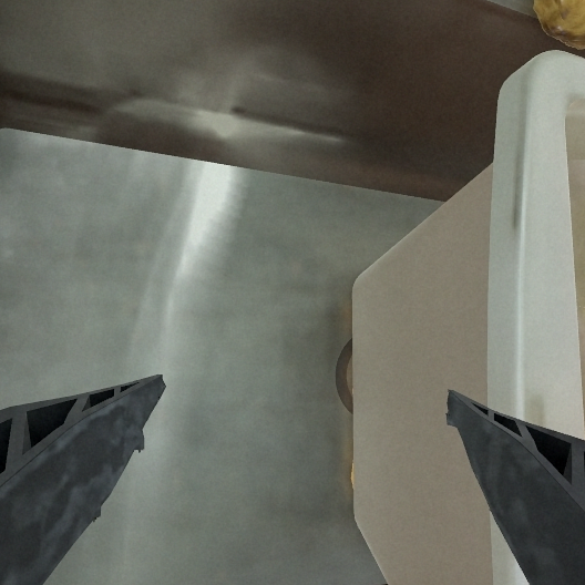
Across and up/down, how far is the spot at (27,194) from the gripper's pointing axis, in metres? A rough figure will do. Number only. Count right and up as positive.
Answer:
[-0.26, 0.07]
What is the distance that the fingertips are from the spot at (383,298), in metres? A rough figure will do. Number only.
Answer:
0.24
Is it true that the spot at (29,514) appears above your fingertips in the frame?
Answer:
no
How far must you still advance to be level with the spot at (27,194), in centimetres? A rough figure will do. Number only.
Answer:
28
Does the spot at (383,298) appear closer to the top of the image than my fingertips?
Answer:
yes
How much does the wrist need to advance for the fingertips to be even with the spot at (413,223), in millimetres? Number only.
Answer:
393
